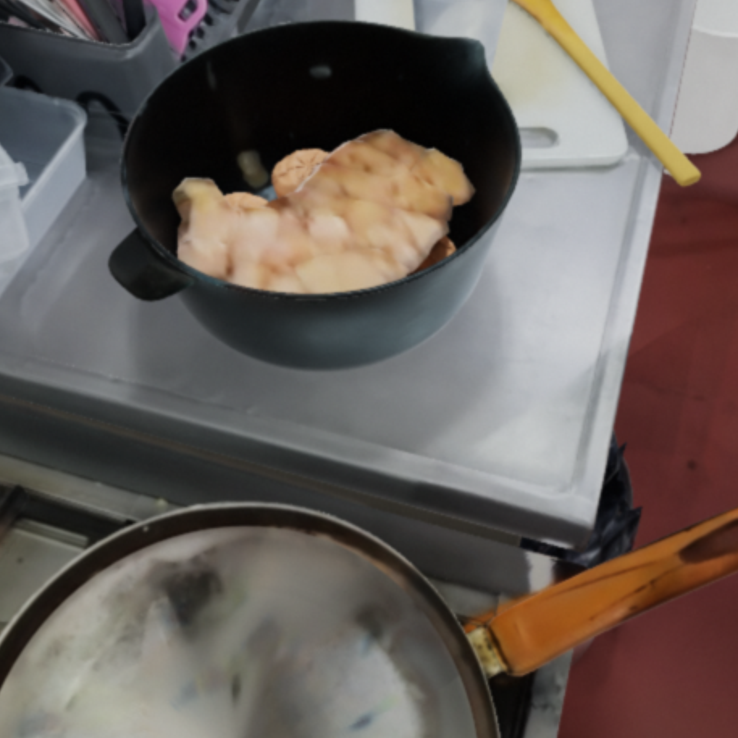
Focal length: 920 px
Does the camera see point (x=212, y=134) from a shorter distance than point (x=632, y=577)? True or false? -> False.
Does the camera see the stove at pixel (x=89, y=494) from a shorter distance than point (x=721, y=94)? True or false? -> True.
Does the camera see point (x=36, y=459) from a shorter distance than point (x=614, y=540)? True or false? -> True.
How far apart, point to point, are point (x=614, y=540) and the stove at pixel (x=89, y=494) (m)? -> 0.693 meters.
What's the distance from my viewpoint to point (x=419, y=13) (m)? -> 0.603 meters.
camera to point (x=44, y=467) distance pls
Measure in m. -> 0.594 meters.
